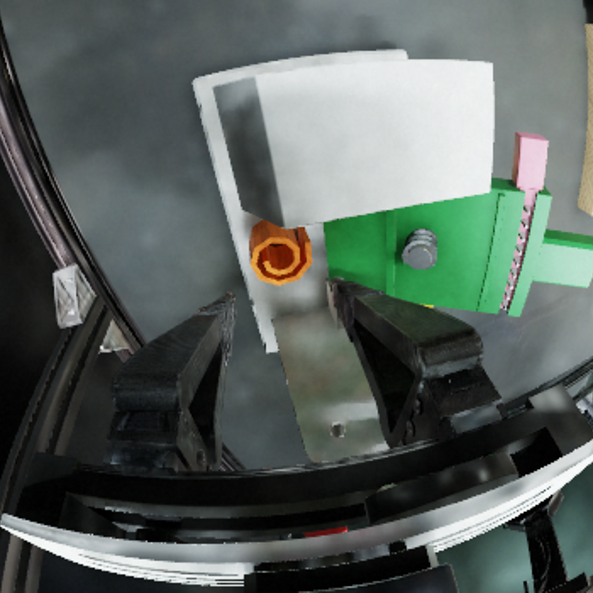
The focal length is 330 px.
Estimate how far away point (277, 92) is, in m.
0.046
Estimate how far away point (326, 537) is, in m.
0.035
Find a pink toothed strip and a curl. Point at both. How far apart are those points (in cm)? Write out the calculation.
Pink toothed strip: pixel (522, 178), depth ~ 11.1 cm
Curl: pixel (295, 263), depth ~ 17.3 cm
Gap across the image ~ 10.5 cm
Depth gap = 17.3 - 11.1 = 6.2 cm
Total distance = sqrt(gap across the image**2 + depth gap**2) = sqrt(10.5**2 + 6.2**2) = 12.2 cm
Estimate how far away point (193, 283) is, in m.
0.224
